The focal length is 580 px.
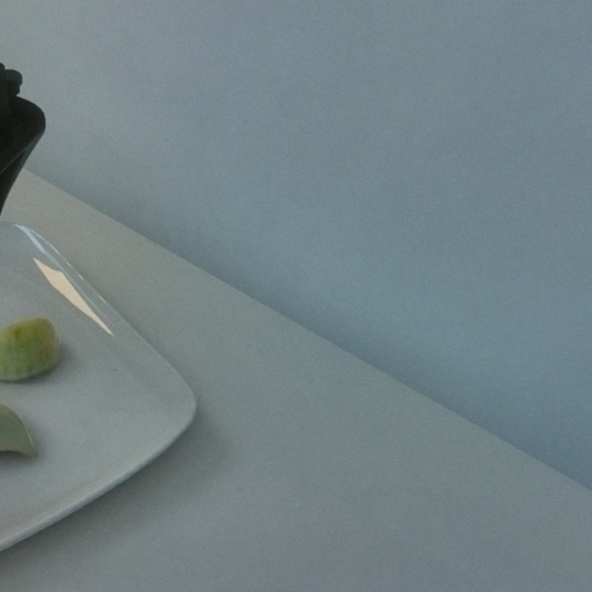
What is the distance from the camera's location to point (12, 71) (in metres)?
0.17

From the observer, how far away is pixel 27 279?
1.283ft

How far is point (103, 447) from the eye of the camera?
0.994 ft

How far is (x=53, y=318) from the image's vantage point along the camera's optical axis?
1.225 ft

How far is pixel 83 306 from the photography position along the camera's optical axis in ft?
1.26

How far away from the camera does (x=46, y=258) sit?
1.316ft

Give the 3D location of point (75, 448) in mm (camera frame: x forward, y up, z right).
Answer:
(297, -80, -116)

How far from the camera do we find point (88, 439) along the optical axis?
1.000 feet

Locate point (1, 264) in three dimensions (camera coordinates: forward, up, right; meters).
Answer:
(0.392, 0.022, -0.205)

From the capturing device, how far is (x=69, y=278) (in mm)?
395

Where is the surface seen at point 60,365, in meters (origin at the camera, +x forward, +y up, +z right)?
(0.342, -0.042, -0.142)

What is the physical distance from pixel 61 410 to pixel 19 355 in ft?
0.13

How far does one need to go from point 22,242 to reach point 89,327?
3.47 inches

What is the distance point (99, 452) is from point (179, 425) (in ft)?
0.14

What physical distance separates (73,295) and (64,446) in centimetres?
12.6

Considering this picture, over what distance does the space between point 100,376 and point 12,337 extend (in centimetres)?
5.7

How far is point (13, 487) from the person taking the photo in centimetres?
26.8
